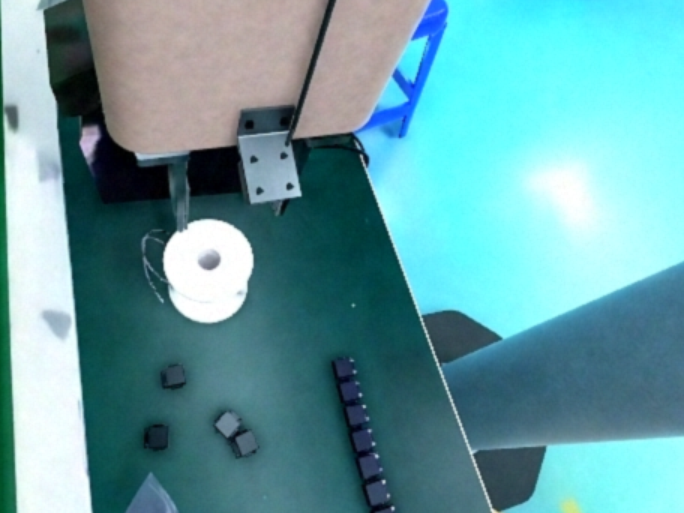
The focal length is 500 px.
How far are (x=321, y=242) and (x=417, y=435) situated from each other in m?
0.187

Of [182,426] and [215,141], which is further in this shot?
[182,426]

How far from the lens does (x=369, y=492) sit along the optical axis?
1.292ft

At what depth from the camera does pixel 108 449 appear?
365 mm

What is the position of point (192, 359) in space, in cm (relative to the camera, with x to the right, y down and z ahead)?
(-12.6, 8.6, 40.6)

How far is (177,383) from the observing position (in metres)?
0.385

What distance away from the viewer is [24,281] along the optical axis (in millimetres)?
387

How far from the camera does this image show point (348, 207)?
0.500 m

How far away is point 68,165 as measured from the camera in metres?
0.441

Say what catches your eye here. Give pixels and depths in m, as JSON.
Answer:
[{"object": "white strip", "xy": [39, 317], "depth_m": 0.380}, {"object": "white solder spool", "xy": [212, 273], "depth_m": 0.374}]

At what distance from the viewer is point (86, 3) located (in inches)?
6.57

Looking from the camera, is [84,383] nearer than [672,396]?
Yes

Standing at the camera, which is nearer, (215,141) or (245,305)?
(215,141)

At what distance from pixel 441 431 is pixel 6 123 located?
0.489 meters

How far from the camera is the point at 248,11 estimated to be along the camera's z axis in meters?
0.180

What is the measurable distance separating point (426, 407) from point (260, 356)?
14.8 centimetres

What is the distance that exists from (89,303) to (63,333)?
1.25 inches

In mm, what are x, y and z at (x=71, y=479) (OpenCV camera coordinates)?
(-198, 162, 346)
